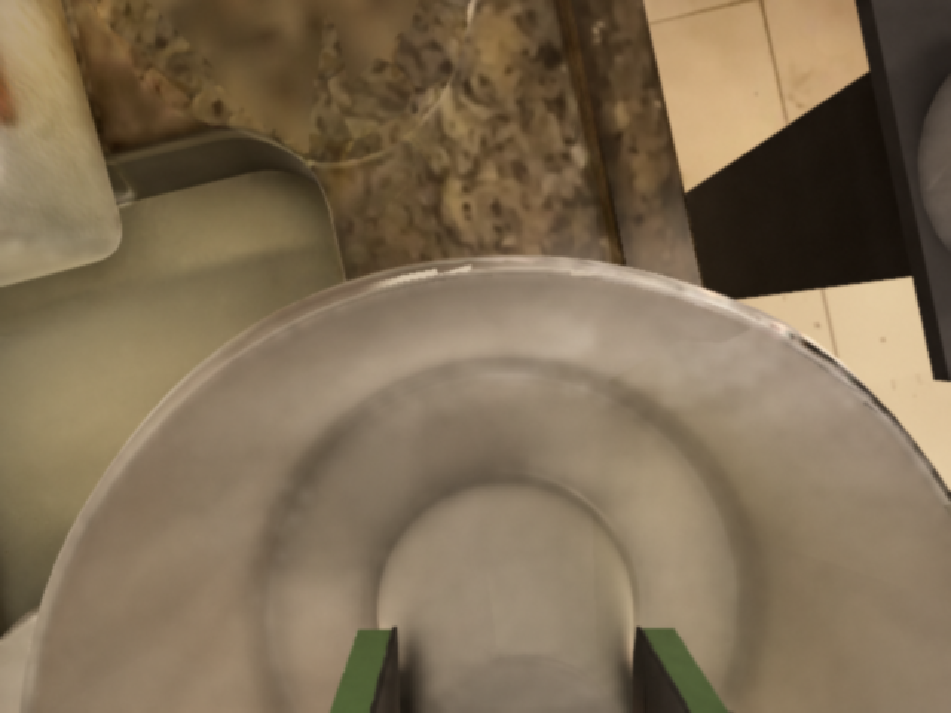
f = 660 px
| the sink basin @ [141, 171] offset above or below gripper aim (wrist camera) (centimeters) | up 17.1 |
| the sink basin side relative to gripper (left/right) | left |
